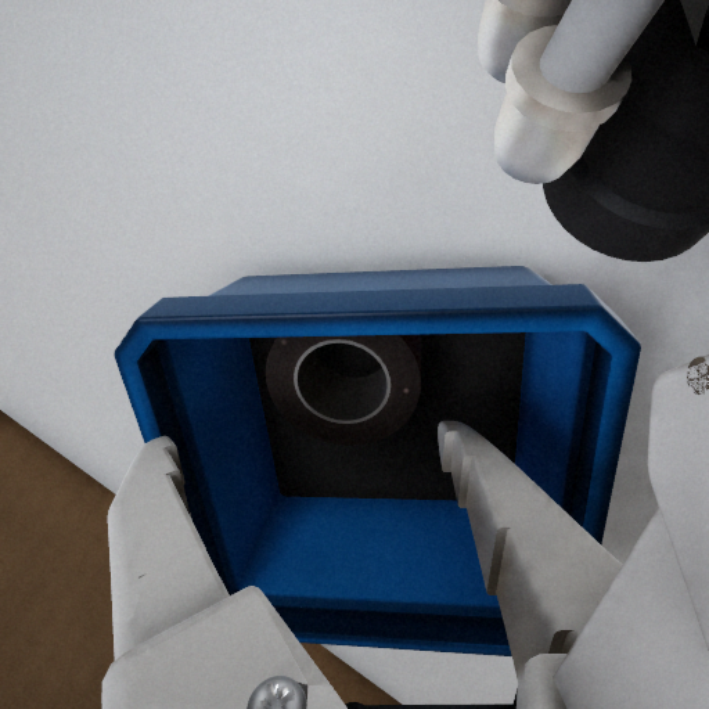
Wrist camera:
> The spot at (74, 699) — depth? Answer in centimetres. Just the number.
16.5
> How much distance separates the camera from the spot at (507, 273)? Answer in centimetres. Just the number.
13.9
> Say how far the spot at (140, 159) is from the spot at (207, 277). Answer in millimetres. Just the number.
39
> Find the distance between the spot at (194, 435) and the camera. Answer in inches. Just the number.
5.4
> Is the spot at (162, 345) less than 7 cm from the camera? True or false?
False
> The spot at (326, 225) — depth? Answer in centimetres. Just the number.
15.0
